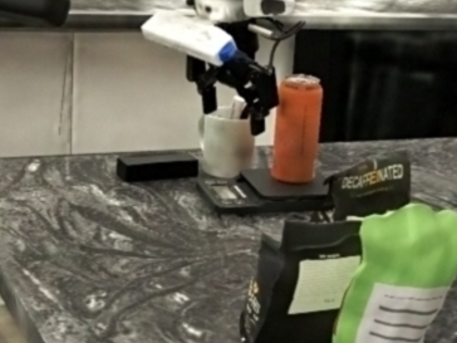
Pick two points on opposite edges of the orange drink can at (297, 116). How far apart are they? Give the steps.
Actual span ≈ 16.7 cm
Edges: (292, 185), (301, 74)
Span in the image = √((301 - 292)² + (185 - 74)²) = 111 px
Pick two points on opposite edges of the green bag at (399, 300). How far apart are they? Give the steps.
Actual span ≈ 10.0 cm
Edges: (347, 286), (438, 311)
Span in the image = √((438 - 347)² + (311 - 286)²) = 94 px
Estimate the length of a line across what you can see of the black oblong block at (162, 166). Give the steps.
Actual span ≈ 12.6 cm
Edges: (116, 170), (198, 163)
Span in the image = √((198 - 116)² + (170 - 163)²) = 82 px
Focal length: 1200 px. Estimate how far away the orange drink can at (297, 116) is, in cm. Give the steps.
Distance from the camera = focal length · actual span / span in the image = 1200 · 16.7 / 111 = 180.5 cm
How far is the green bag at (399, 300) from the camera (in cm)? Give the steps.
Distance from the camera = focal length · actual span / span in the image = 1200 · 10.0 / 94 = 127.7 cm
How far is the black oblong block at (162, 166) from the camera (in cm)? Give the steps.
Distance from the camera = focal length · actual span / span in the image = 1200 · 12.6 / 82 = 184.4 cm
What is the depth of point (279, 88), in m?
1.76
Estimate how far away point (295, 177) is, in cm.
178.3
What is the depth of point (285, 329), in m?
1.29
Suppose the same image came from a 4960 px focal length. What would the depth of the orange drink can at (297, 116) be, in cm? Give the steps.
Distance from the camera = focal length · actual span / span in the image = 4960 · 16.7 / 111 = 746.2 cm
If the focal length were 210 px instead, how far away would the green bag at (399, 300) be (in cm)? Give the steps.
Distance from the camera = focal length · actual span / span in the image = 210 · 10.0 / 94 = 22.3 cm
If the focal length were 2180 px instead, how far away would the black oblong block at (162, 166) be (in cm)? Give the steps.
Distance from the camera = focal length · actual span / span in the image = 2180 · 12.6 / 82 = 335.0 cm
